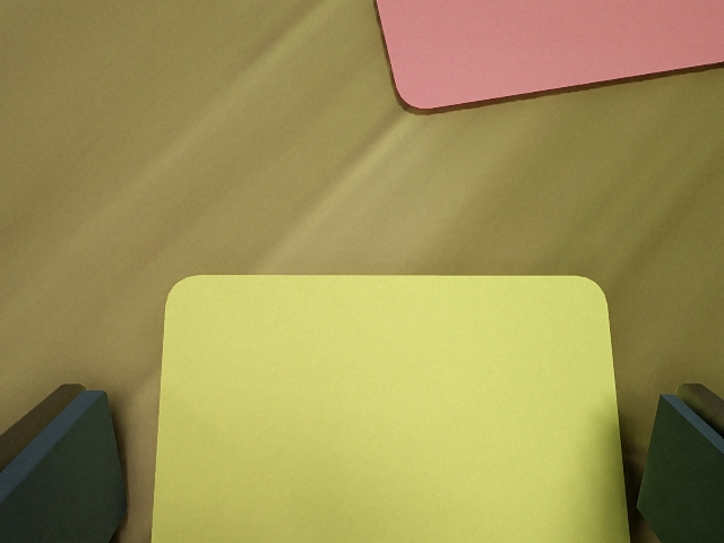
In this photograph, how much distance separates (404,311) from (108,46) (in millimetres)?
73

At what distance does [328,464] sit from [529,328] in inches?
1.61

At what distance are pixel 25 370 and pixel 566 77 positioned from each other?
109 millimetres

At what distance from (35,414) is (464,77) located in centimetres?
8.7

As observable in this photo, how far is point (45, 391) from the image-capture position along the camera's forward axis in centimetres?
8.0

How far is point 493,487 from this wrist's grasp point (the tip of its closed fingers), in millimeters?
21

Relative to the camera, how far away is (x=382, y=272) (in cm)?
8.7

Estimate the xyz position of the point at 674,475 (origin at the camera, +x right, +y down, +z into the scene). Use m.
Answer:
(0.043, 0.028, 0.067)

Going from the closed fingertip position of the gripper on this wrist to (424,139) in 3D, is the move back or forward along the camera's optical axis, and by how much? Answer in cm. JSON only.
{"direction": "forward", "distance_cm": 1.8}

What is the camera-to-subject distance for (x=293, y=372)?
81 mm

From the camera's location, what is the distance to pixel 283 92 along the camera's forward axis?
92 millimetres

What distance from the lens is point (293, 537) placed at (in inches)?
3.02

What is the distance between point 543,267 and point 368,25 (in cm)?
5.7

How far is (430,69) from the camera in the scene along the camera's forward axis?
9.2cm

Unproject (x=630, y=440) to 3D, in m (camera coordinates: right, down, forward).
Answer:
(0.046, 0.029, 0.085)

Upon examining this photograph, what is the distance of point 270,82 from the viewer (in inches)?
3.61

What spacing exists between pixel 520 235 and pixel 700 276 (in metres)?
0.034

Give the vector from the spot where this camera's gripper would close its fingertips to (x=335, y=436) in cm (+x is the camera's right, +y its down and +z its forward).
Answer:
(-0.7, 0.0, 0.6)

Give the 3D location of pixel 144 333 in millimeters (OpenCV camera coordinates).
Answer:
(-36, 10, 82)

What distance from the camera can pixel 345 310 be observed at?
8.3 centimetres

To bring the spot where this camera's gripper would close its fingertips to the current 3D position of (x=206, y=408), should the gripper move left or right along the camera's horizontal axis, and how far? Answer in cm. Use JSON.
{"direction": "left", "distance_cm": 2.8}

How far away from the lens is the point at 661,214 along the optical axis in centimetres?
9.2
